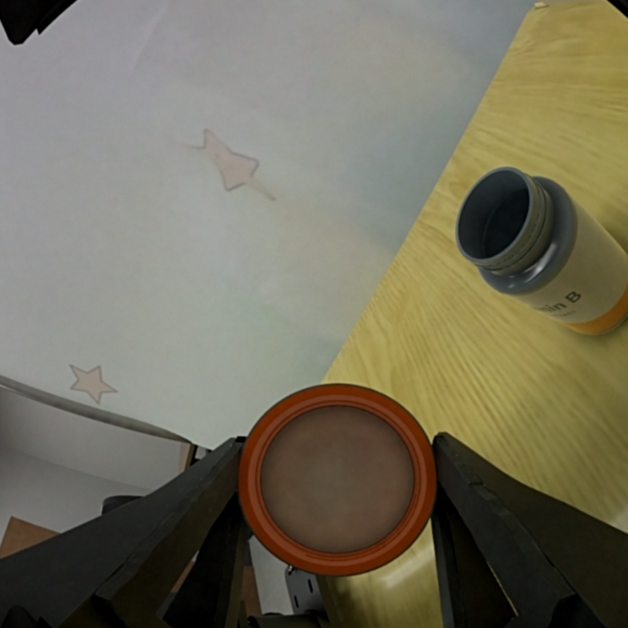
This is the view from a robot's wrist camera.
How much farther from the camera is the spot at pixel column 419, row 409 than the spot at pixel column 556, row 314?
13.6 cm
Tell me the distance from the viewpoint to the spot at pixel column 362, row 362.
36.7 cm
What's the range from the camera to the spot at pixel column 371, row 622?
22.1 cm
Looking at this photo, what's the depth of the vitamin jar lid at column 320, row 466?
9.5 cm
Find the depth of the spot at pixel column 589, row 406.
13.8 cm
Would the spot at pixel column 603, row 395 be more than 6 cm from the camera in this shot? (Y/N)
Y
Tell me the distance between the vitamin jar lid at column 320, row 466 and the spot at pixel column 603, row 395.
14.4 cm
